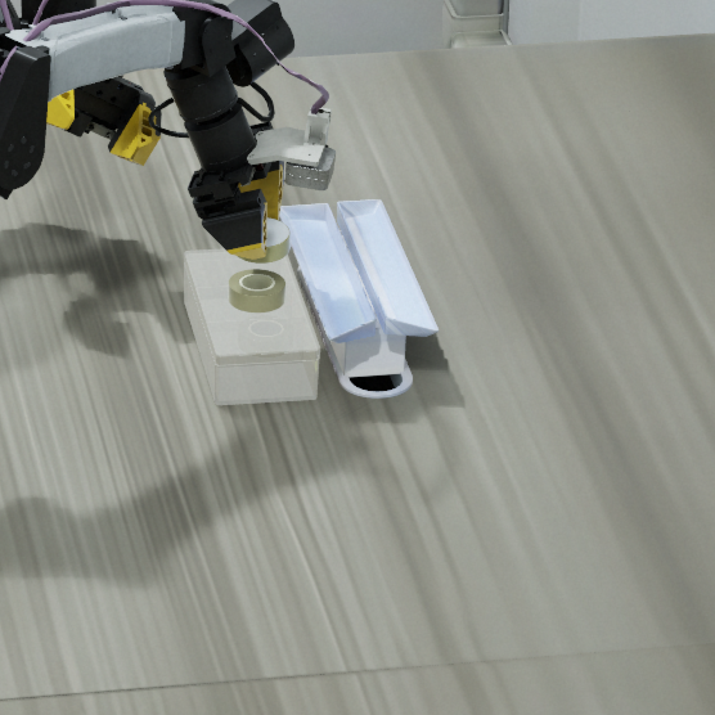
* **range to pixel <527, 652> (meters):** 4.10
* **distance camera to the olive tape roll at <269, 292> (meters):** 4.50
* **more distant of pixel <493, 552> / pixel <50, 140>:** pixel <50, 140>
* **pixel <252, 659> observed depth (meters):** 4.08
